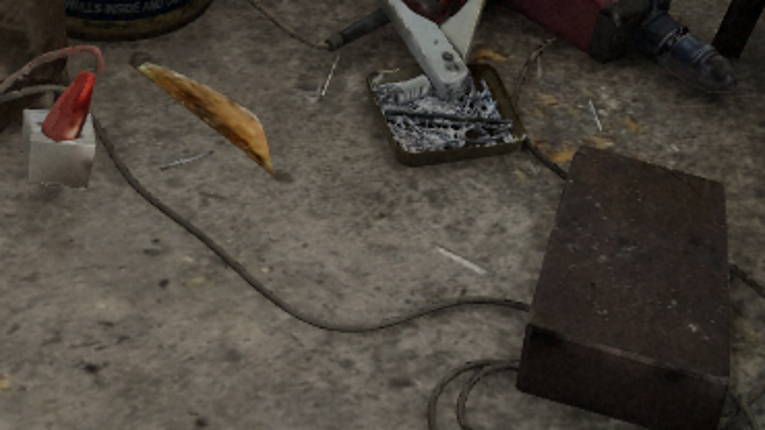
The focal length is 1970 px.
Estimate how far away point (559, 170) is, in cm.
148.3
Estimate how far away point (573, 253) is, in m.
1.33
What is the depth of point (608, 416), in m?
1.29
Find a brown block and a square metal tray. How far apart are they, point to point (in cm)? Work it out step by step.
Brown block: at (648, 230), depth ≈ 136.6 cm
Square metal tray: at (433, 160), depth ≈ 148.4 cm
Difference across the image ≈ 14.2 cm
Depth difference = 148.4 - 136.6 = 11.8 cm
Distance = √(difference across the image² + depth difference²) = √(14.2² + 11.8²) = 18.5 cm
